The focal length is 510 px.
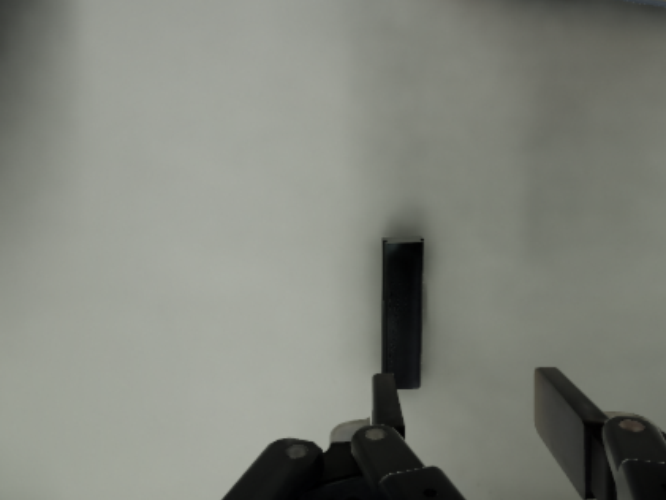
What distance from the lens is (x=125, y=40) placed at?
0.736 feet

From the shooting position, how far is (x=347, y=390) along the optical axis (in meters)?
0.251

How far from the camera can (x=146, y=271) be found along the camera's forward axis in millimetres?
243

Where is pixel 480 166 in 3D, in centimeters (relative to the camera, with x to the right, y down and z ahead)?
(6.6, -3.7, 23.0)

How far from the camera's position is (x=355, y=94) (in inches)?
8.89

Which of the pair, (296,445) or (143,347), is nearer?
(296,445)

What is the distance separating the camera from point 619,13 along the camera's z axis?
0.712 feet

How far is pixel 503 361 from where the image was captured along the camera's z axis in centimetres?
24.6

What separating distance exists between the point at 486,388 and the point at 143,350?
0.168 meters

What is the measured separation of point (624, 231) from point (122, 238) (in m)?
0.232

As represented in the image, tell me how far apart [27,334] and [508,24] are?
0.265 metres

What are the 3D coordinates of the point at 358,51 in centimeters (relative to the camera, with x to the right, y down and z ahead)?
(1.1, -8.6, 22.3)

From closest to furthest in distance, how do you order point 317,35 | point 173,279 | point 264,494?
point 264,494 → point 317,35 → point 173,279

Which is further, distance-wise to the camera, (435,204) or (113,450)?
(113,450)

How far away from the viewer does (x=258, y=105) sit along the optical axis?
228 millimetres

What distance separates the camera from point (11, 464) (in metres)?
0.262

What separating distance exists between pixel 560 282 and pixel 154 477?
0.730 ft

